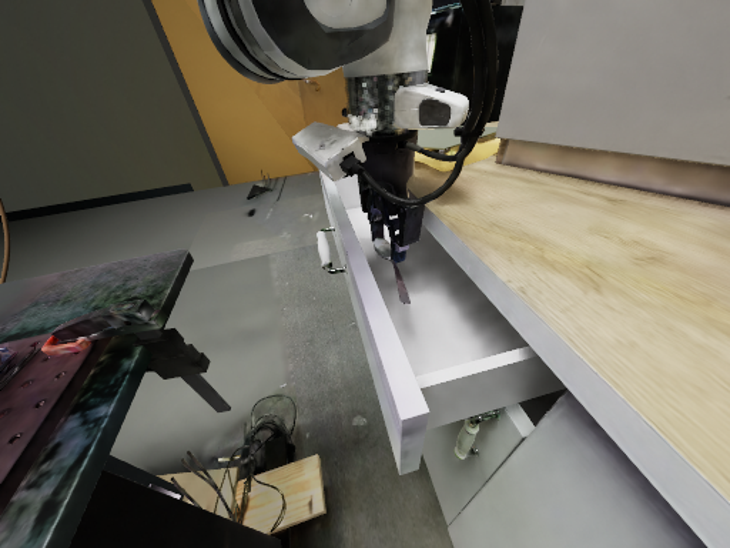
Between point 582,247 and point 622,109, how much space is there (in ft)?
0.58

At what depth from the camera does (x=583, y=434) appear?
0.19 metres

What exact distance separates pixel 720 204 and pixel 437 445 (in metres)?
0.61

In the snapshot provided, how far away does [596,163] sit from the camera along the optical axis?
1.064 feet

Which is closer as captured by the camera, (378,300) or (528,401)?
(378,300)

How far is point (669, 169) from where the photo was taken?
0.921ft

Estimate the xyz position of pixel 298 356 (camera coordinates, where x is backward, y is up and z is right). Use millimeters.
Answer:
(-1197, -384, -311)

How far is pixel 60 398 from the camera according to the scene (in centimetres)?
20.9

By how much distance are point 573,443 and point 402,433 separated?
5.46 inches

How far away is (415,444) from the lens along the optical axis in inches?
7.73

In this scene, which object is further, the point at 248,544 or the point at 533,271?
the point at 248,544

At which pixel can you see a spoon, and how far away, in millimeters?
(382, 247), 413 millimeters

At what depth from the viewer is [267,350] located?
1235 millimetres

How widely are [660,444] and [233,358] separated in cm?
137.3

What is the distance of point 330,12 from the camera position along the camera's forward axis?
0.561 feet

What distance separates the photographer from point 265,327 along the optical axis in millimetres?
1347

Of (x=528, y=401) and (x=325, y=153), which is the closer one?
(x=325, y=153)

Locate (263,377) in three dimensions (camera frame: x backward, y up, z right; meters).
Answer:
(-1.126, -0.456, -0.449)
